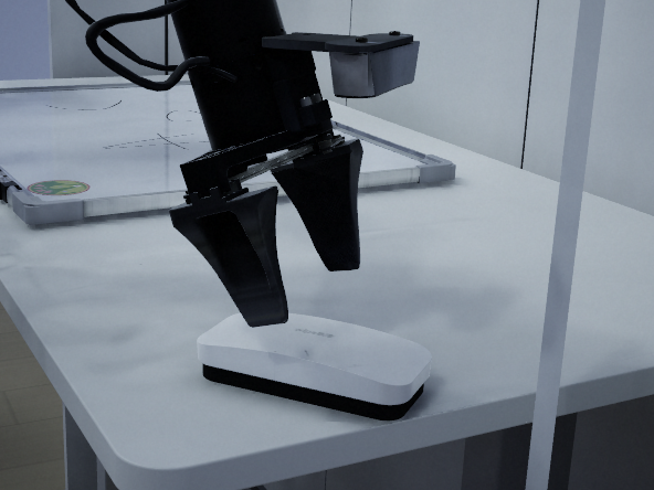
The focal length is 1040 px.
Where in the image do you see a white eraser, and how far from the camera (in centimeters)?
[328,349], 57.1 centimeters

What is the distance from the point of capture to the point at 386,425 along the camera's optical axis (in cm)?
55.6

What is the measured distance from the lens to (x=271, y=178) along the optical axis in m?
1.00

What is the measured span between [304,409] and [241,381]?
43 mm

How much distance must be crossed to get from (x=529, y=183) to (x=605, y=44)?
6.32 inches

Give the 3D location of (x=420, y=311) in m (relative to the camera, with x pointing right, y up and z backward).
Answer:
(0.064, -0.046, -0.718)

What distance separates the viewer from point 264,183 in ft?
3.17

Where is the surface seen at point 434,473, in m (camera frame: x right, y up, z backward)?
(0.143, -0.304, -1.383)

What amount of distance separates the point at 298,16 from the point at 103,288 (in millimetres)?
944

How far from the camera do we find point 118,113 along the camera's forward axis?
128.7 cm

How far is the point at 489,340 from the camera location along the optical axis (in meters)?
0.67

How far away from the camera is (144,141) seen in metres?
1.14

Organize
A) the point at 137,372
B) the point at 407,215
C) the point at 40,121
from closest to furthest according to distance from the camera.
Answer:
the point at 137,372, the point at 407,215, the point at 40,121

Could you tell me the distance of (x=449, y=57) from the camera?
125.4cm

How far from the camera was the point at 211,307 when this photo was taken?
27.91 inches

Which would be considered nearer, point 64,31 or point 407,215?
point 407,215

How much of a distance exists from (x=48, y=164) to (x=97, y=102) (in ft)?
1.17
